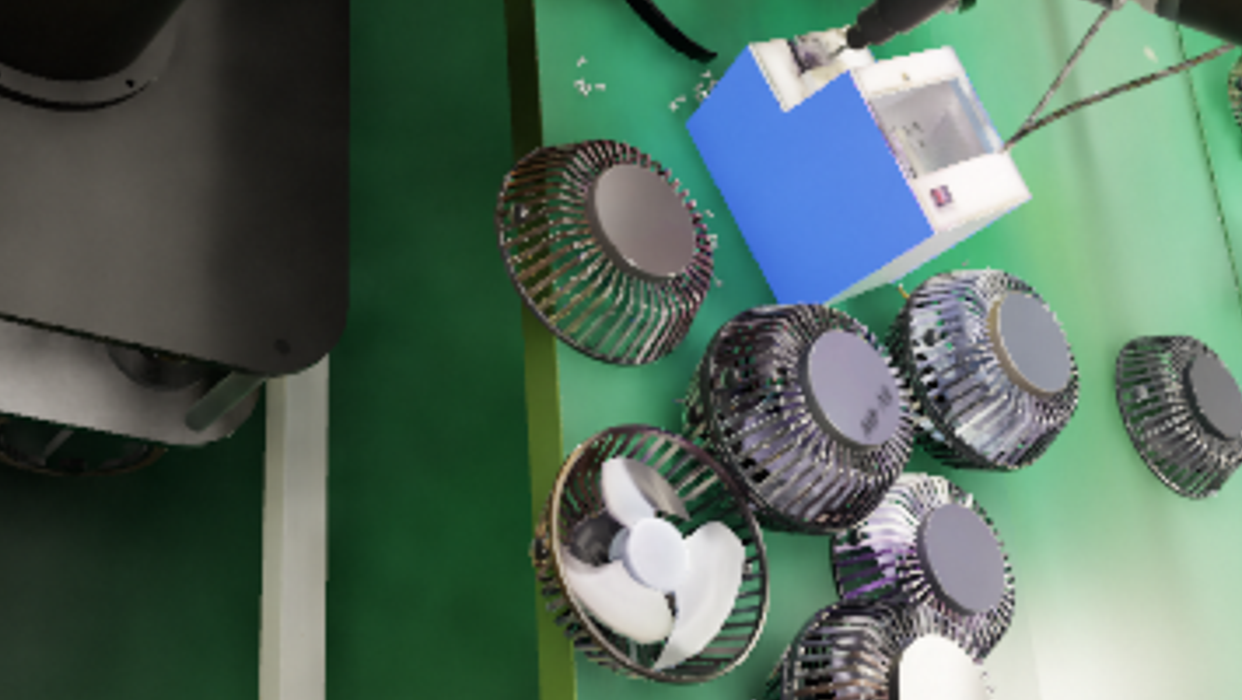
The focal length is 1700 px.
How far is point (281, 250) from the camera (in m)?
1.282
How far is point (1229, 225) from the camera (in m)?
1.632
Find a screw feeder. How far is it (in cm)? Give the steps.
Pixel: (848, 127)
Endpoints: (731, 211), (972, 84)
Size in the image = sqrt((972 - 731)^2 + (211 - 84)^2) = 272 px
Physical size ≈ 18.1 cm
Distance from the camera = focal length * physical size / size in the image = 1700 * 18.1 / 272 = 113.1 cm
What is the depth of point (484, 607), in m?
1.786
